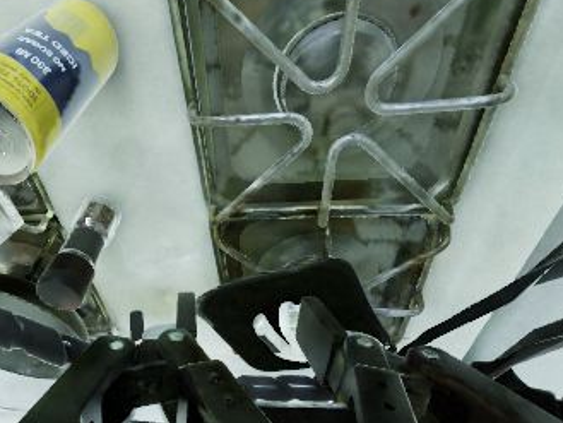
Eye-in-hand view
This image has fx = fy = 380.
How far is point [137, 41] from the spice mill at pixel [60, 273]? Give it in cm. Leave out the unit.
18.6
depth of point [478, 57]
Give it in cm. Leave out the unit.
32.8
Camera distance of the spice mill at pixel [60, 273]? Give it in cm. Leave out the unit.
27.7
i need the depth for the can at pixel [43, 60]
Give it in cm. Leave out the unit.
19.2
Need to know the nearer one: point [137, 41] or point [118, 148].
point [137, 41]
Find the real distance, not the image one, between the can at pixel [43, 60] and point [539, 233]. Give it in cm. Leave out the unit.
40.6
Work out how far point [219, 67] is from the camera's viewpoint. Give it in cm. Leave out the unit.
32.6
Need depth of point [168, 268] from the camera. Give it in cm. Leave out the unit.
43.1
